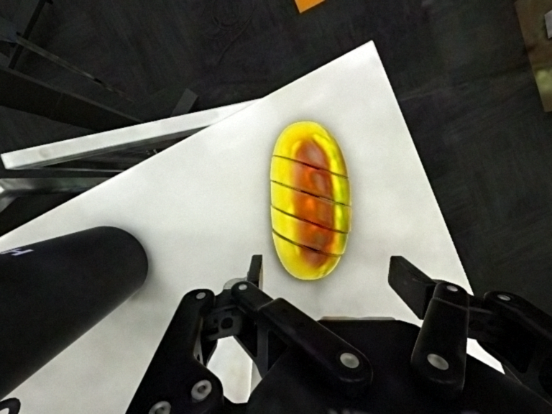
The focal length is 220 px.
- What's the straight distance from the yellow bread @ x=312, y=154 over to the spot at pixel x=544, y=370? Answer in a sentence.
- That's roughly 7 inches.
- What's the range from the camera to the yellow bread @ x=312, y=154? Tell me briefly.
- Somewhere near 8 inches.
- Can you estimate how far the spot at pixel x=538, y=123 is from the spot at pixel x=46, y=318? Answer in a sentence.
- They're about 79 inches apart.
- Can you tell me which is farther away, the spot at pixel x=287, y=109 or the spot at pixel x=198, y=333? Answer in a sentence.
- The spot at pixel x=287, y=109 is the more distant one.
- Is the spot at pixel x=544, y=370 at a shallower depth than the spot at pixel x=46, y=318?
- Yes.
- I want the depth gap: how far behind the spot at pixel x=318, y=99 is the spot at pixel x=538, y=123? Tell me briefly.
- Something like 40 inches.
